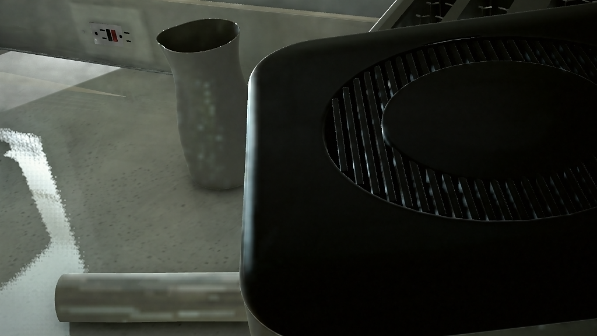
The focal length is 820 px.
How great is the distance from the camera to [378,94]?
1.014 feet

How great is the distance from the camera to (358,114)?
0.973 ft

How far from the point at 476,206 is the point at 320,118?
0.069 metres

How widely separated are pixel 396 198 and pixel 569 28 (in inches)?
4.66

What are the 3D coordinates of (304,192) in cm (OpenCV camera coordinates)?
(0.2, 0.7, 25.4)

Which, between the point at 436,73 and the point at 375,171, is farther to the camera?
the point at 436,73

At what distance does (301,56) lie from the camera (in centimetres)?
33.1

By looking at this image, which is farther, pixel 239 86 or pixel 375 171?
pixel 239 86

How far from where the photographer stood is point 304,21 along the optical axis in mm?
953

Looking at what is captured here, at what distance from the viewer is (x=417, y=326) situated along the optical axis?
211 millimetres

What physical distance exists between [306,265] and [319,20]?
743mm

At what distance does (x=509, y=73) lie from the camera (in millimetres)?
297

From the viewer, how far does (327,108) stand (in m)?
0.295

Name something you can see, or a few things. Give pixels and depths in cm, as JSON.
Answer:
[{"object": "grey cylindrical container", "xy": [214, 84], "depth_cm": 79.9}, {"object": "white roll", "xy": [166, 300], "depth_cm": 67.9}]

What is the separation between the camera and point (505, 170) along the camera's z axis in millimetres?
250

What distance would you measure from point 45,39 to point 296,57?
0.935 meters

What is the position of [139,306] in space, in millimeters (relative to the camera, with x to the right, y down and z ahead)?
(-132, 115, 684)

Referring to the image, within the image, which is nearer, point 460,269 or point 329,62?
point 460,269
